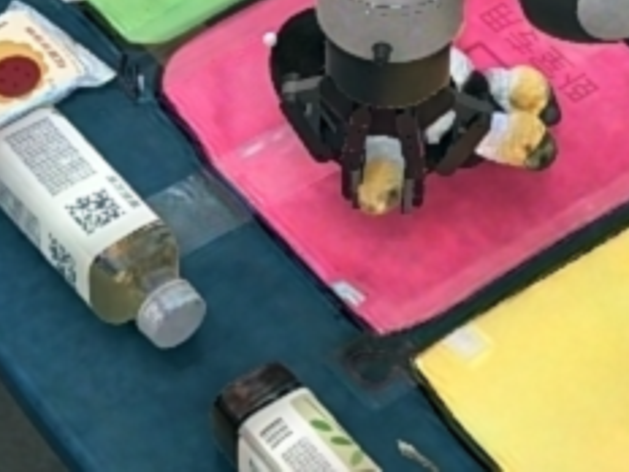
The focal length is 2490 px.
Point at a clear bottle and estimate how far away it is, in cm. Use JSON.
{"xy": [50, 202], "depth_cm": 155.4}
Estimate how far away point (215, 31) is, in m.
1.73
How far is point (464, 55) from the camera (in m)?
1.64
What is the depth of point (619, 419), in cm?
149.0
